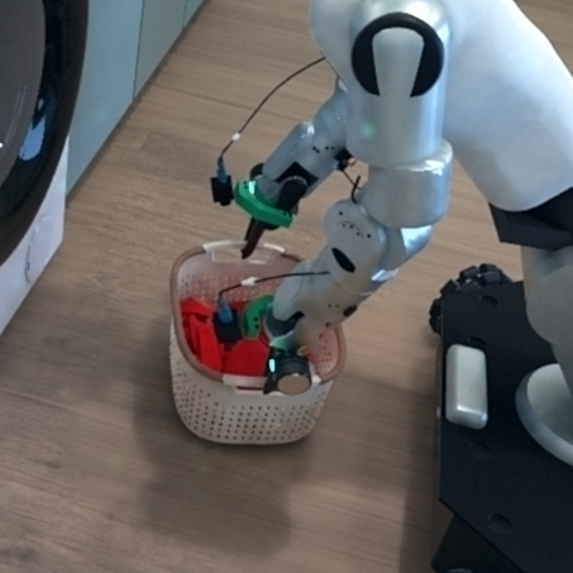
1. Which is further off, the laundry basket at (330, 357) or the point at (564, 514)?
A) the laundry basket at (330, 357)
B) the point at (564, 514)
A
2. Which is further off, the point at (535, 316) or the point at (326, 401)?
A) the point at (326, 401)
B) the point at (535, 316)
A
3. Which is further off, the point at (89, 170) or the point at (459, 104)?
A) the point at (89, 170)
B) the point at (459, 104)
A
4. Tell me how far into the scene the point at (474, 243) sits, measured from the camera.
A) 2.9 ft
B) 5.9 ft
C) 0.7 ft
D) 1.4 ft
B
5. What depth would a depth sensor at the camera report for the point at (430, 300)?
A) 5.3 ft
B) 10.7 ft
A
